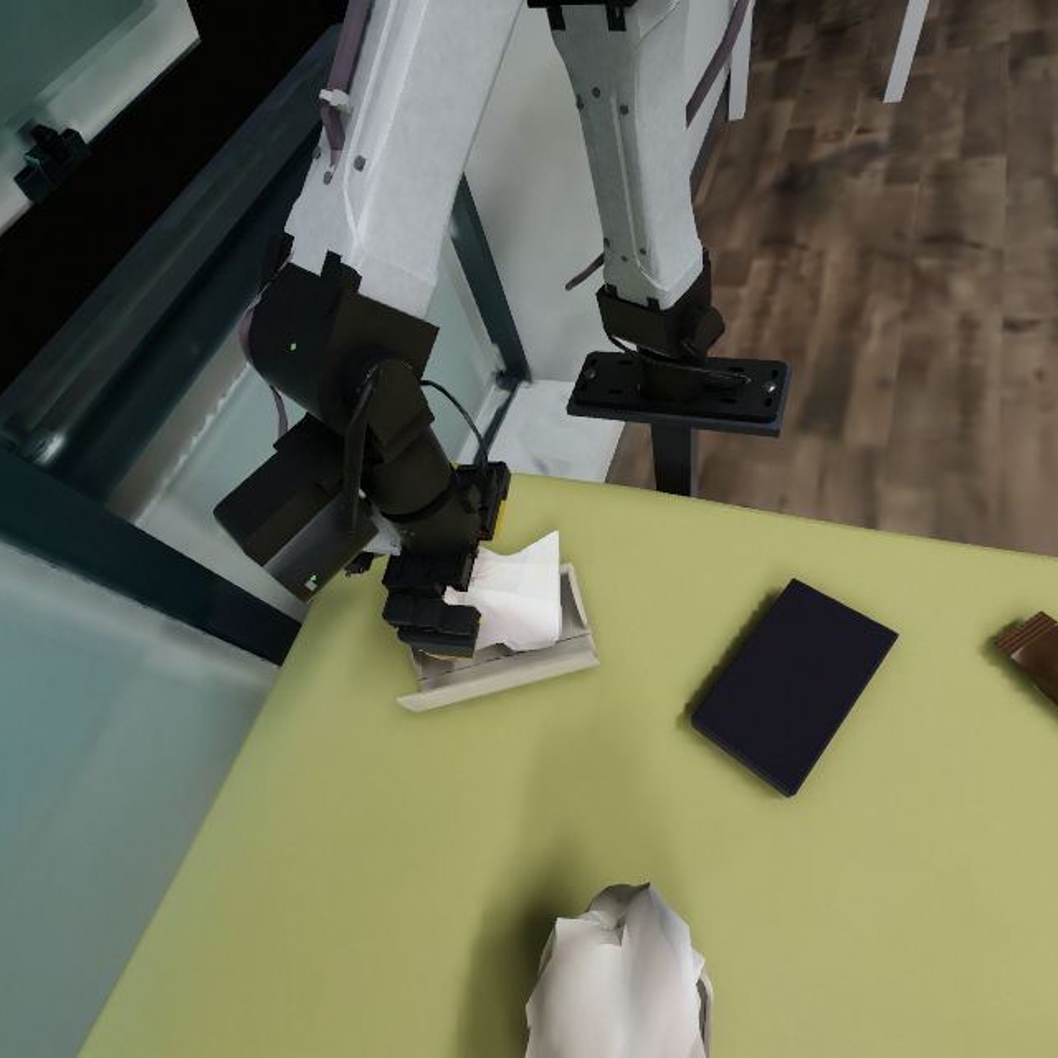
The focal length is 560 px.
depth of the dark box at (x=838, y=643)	40.7 centimeters
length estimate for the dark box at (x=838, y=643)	14.1 centimeters
